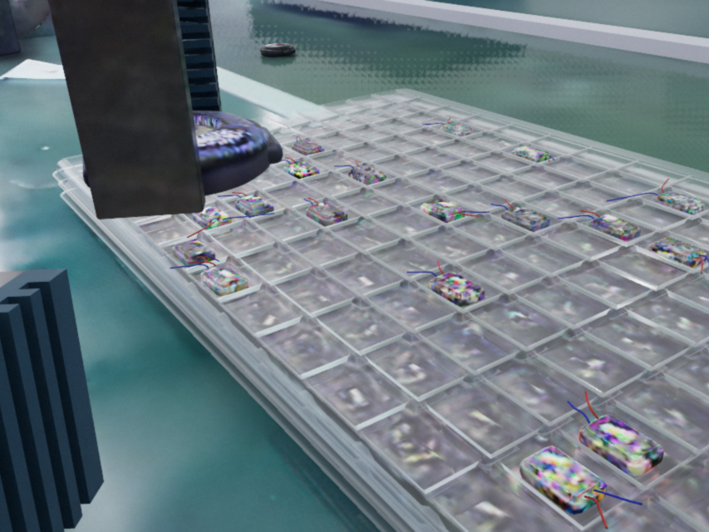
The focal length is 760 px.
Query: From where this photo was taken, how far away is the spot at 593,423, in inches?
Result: About 9.2 inches.
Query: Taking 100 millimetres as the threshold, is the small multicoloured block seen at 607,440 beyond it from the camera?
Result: Yes.
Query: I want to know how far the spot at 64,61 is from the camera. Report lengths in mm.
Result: About 156 millimetres.
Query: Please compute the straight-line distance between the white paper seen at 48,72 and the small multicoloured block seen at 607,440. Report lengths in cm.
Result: About 84.1 centimetres.
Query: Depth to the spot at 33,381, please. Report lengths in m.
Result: About 0.068 metres.
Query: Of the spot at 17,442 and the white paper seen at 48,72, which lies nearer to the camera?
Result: The spot at 17,442.
